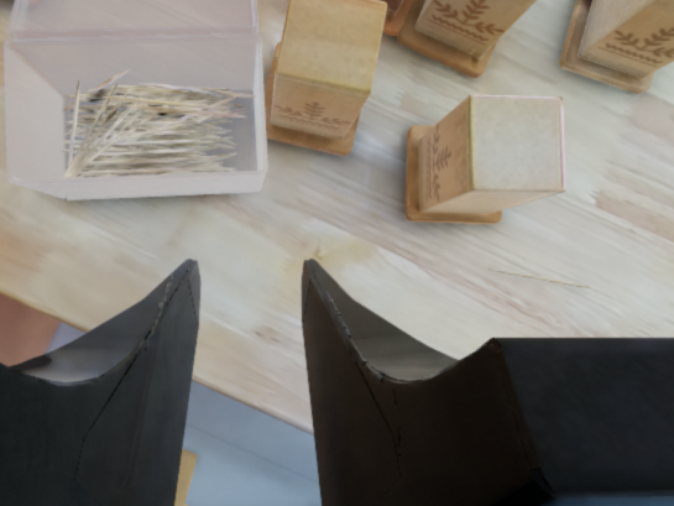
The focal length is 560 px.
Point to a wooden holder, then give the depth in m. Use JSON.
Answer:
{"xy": [471, 68], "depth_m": 0.332}

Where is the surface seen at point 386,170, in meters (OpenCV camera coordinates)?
(0.028, -0.048, 0.329)

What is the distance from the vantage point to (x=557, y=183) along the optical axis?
9.91 inches

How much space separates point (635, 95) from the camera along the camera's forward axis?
354 millimetres

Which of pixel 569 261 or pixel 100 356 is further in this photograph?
pixel 569 261

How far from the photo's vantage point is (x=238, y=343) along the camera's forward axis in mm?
312

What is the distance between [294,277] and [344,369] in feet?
0.74

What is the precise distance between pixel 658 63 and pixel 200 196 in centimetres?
26.7

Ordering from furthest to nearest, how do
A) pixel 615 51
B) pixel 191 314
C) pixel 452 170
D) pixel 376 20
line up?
pixel 615 51, pixel 452 170, pixel 376 20, pixel 191 314

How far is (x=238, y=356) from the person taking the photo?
0.31 m

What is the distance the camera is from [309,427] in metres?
0.32

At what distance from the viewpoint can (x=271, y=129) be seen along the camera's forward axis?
0.31 meters

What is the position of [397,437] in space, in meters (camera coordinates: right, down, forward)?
(0.007, 0.021, 0.063)

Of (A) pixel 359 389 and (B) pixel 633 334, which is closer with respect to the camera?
(A) pixel 359 389

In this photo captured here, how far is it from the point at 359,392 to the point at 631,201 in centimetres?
32.3

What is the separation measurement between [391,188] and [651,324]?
0.17m

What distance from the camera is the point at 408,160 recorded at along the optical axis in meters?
0.33

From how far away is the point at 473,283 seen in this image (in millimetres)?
333
